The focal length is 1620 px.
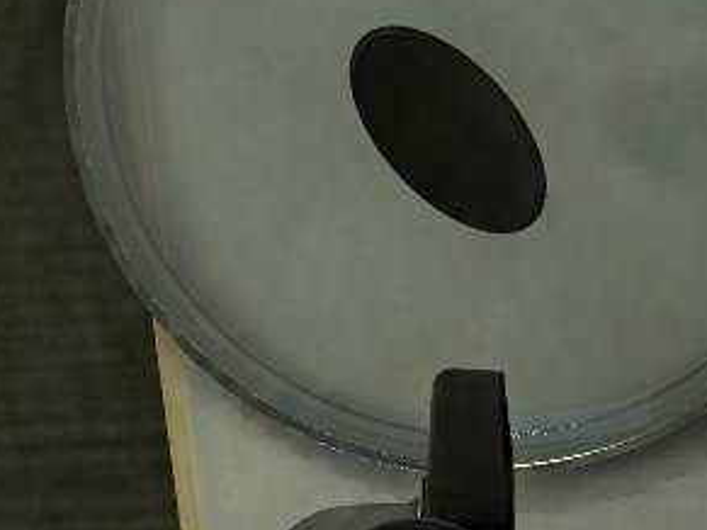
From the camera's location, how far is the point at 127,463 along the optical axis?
102.6cm

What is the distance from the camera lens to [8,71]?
37.91 inches

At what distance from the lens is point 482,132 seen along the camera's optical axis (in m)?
0.41

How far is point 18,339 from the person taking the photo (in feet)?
3.32

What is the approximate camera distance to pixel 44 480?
3.408 ft

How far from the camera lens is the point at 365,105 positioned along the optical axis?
411 millimetres

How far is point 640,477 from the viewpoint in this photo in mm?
498

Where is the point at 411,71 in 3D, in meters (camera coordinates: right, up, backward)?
(0.015, 0.049, -0.407)

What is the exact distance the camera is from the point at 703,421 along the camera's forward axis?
1.605 ft
